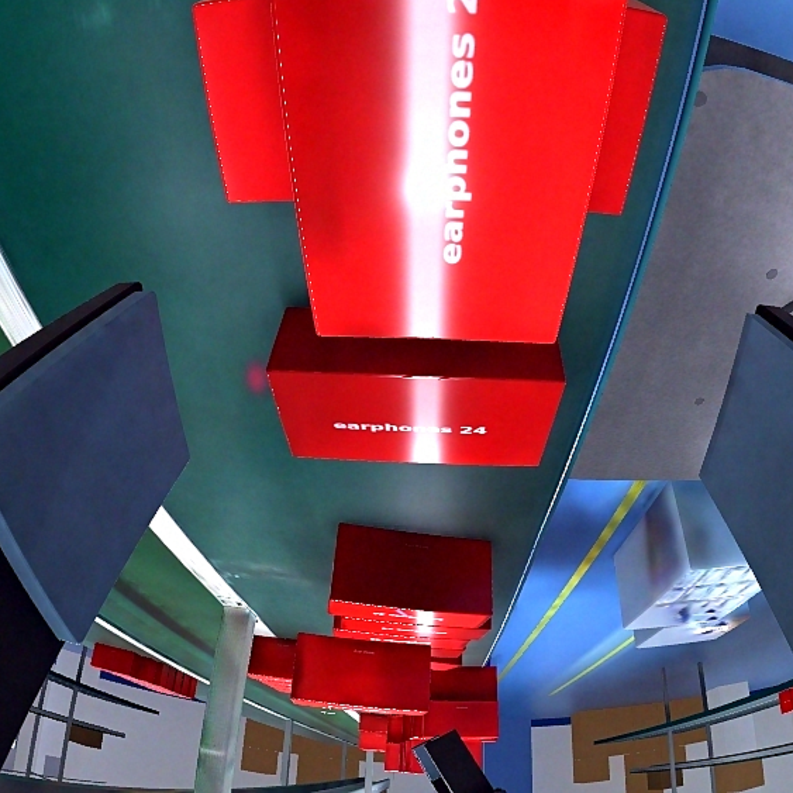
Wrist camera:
pre-approach fingertip alignment for the red box located at column 420, row 566 - 19 millimeters left; 270 millimeters down
pixel column 403, row 562 left/right from fingers - 31 millimeters left
Vertical TCP aim correction toward pixel column 403, row 562 (wrist cam) - down
